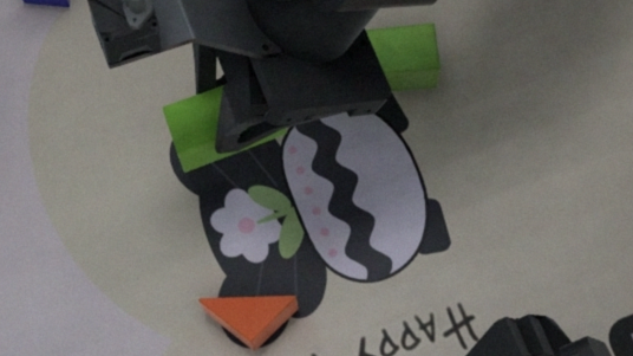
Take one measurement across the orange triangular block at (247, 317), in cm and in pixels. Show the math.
Physical size ≈ 2.9 cm
Edge pixels: (247, 296), (249, 347)
Apparent size = √((249 - 247)² + (347 - 296)²) = 51 px
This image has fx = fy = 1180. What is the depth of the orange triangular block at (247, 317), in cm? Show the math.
Depth = focal length × physical size / apparent size = 1180 × 2.9 / 51 = 67.1 cm
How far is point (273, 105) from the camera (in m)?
0.527
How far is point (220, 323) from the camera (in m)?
0.670
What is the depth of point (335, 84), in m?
0.544
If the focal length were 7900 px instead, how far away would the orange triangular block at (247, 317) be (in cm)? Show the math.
Depth = focal length × physical size / apparent size = 7900 × 2.9 / 51 = 449.2 cm
